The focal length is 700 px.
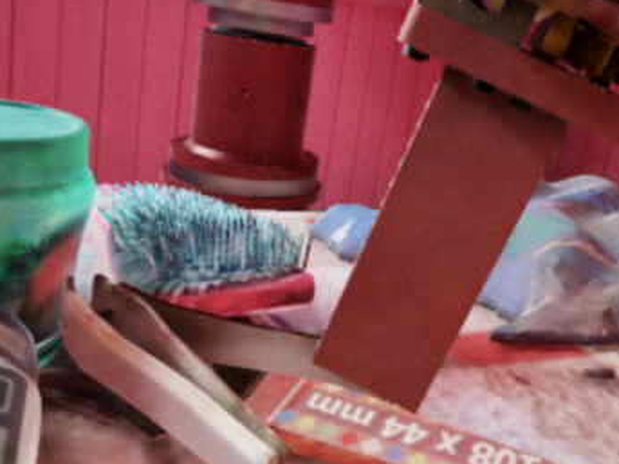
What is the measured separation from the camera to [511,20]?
0.310 feet

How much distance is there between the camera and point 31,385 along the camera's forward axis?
0.166m

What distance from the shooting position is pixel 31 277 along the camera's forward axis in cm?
22.2

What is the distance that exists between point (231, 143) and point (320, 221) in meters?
0.252

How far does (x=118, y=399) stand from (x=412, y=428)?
0.082 m

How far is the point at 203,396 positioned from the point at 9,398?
5.4 cm

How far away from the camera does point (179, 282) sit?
0.229 m

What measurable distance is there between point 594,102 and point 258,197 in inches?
20.06

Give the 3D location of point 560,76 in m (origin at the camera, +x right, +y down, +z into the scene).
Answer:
(0.036, -0.022, 0.095)

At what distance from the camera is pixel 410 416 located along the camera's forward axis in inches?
7.99

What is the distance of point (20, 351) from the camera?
17.8 centimetres

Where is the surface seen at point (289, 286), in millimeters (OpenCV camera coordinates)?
(-6, 18, 245)

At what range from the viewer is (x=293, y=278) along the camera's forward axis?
247 millimetres

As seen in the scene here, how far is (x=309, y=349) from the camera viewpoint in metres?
0.150
